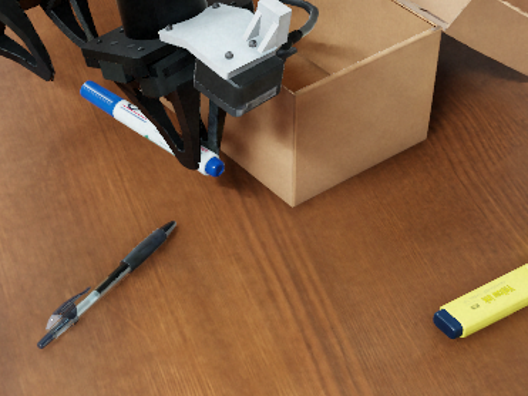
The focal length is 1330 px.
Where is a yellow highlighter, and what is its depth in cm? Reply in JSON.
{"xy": [484, 302], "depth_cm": 85.8}
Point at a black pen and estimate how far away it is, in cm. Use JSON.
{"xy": [63, 321], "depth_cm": 86.7}
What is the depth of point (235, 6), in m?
0.86
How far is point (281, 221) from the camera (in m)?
0.95
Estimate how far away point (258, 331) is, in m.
0.87
